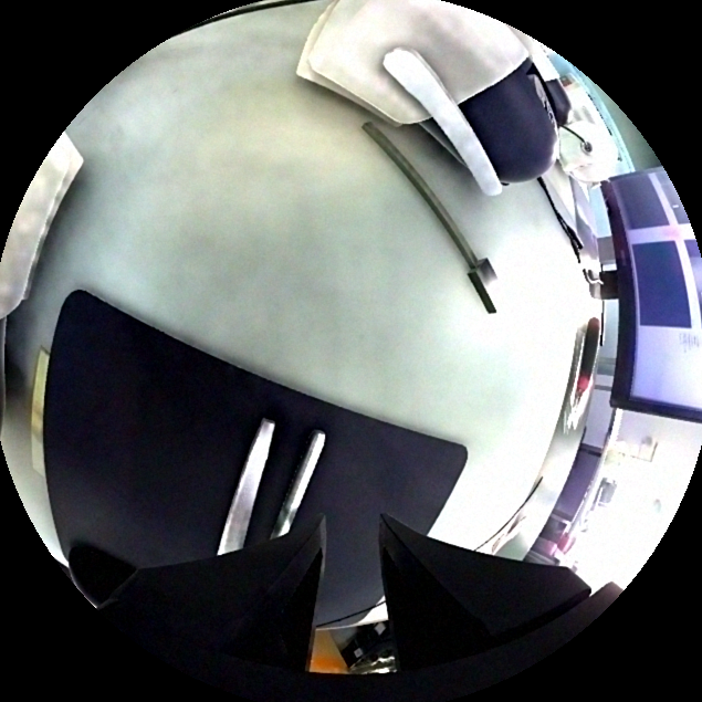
> So how far away from us is the brush @ x=481, y=274 in this picture?
0.154 metres
> Is the metal tweezers @ x=250, y=486 nearer the camera than the spot at pixel x=494, y=438 is? Reply YES or NO.
YES
> Taking depth into account, what's the distance between the brush @ x=481, y=274 and the spot at pixel x=241, y=369?
0.162 metres
> How far away from the viewer does the spot at pixel x=249, y=255 sit?
0.108 metres
> How far off is the spot at pixel x=143, y=393 from whoever took this picture?
0.088 metres
> Can you measure the spot at pixel x=249, y=255 to the metal tweezers @ x=250, y=486?
0.113 metres
